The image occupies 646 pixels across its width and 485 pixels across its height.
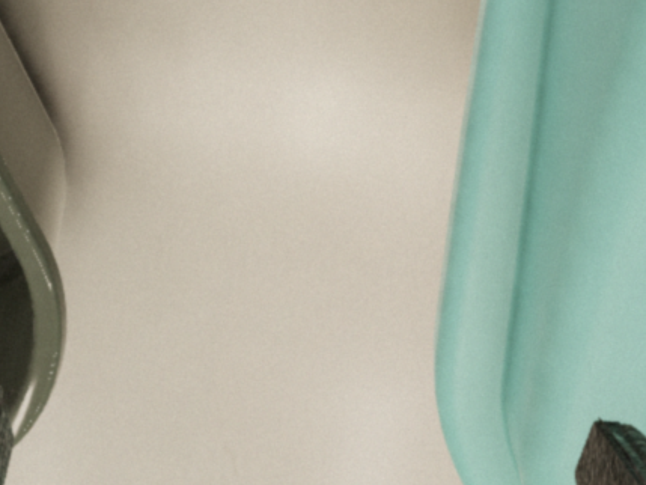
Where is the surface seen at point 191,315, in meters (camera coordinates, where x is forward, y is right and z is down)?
(0.376, -0.036, 0.020)

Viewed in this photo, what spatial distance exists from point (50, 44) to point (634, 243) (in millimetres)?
186

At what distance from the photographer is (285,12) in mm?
323

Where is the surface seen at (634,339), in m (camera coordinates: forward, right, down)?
(0.212, 0.048, 0.015)

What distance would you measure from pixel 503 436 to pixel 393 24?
10.8 cm

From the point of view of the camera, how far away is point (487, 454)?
0.869ft

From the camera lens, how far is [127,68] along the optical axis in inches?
13.30

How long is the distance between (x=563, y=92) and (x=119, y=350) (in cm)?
20.9

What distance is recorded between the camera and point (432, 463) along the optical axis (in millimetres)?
392

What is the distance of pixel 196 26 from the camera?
329mm

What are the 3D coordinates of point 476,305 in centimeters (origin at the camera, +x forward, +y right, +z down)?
(24.7, 2.8, 1.1)

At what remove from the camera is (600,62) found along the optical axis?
0.190m

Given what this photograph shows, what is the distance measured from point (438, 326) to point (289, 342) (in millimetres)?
125

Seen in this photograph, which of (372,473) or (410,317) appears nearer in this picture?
(410,317)

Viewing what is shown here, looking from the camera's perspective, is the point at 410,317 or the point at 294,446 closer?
the point at 410,317

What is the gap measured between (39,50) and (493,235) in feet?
0.490

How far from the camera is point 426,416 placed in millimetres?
383

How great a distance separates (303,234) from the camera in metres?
0.356

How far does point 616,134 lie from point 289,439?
0.225m

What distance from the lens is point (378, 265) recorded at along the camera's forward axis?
1.175 feet
